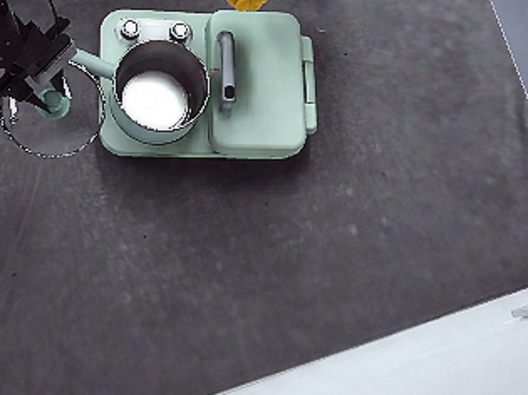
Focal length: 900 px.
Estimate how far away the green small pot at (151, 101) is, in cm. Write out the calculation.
True span ≈ 16.3 cm
Edges: (110, 106), (190, 48)
Span in pixels = √((190 − 110)² + (106 − 48)²) = 99 px
Distance = focal length × true span ÷ span in pixels = 900 × 16.3 ÷ 99 = 148.2 cm
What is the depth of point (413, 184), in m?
1.666
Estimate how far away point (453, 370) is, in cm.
86.6
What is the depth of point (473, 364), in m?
0.867
